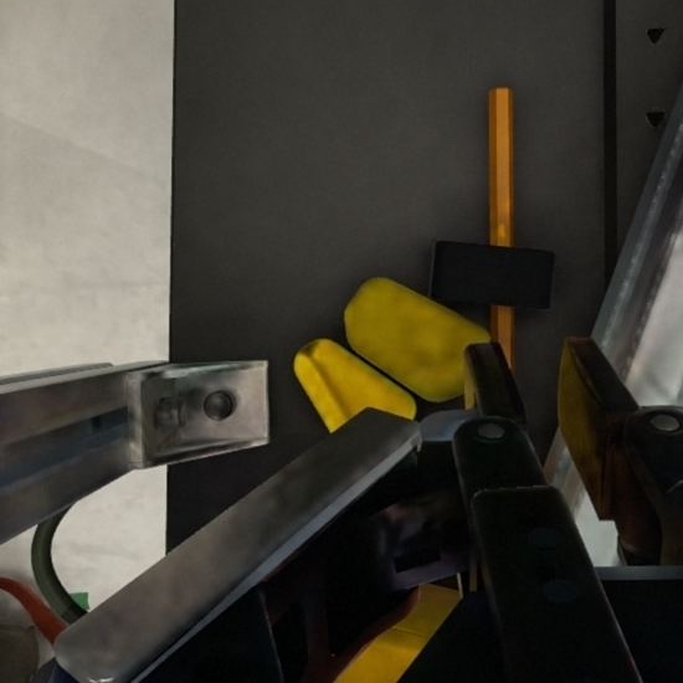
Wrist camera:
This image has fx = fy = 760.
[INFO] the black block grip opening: 2cm
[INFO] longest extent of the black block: 4cm
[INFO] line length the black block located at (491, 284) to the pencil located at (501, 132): 5cm
